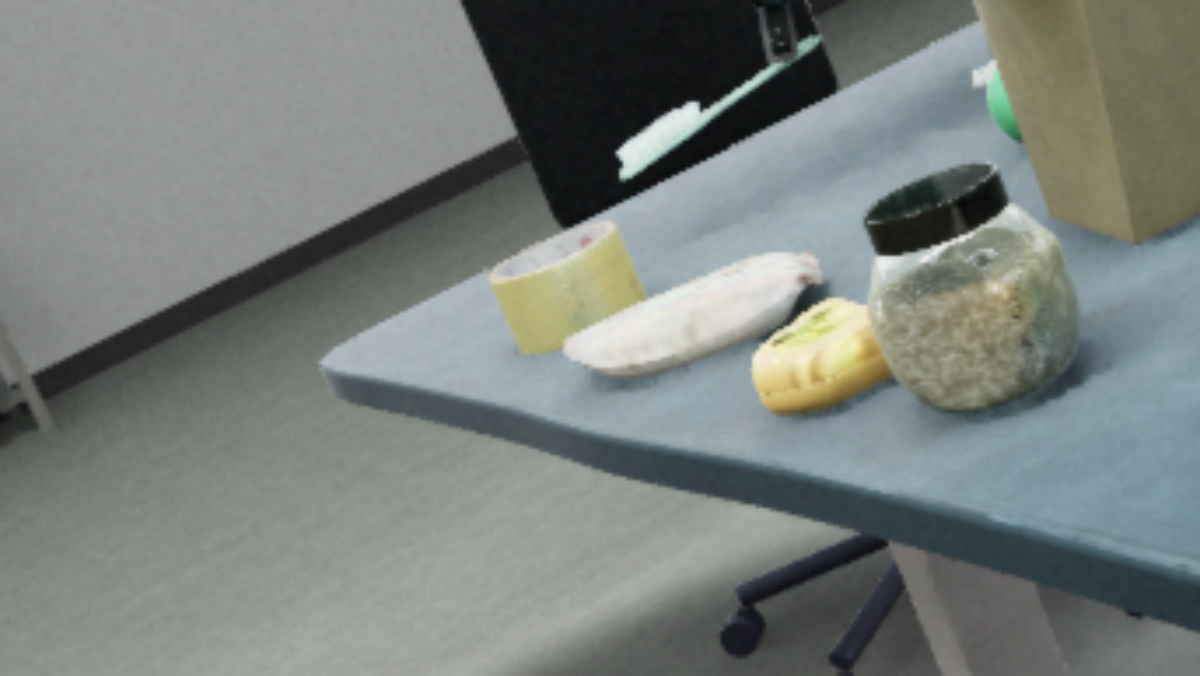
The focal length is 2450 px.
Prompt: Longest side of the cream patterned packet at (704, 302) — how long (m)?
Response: I'd guess 0.14 m.

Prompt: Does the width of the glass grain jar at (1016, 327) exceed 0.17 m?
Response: no

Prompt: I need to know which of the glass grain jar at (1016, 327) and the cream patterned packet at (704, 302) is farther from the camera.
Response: That's the cream patterned packet.

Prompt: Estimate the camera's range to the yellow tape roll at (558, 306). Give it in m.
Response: It's 1.55 m away.

